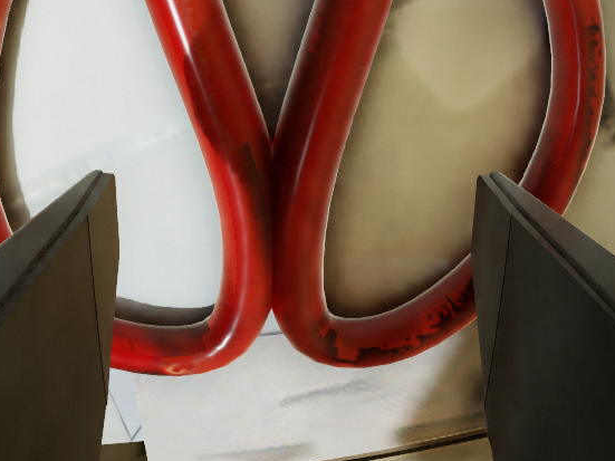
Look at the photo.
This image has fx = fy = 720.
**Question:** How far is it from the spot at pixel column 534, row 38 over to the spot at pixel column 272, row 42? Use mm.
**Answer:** 44 mm.

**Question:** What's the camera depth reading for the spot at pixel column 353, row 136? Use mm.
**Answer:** 120 mm.

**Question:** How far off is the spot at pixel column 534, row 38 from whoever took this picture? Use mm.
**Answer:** 114 mm.

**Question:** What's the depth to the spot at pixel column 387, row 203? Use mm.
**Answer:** 127 mm.

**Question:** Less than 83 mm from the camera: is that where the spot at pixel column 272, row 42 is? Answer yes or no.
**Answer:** No.

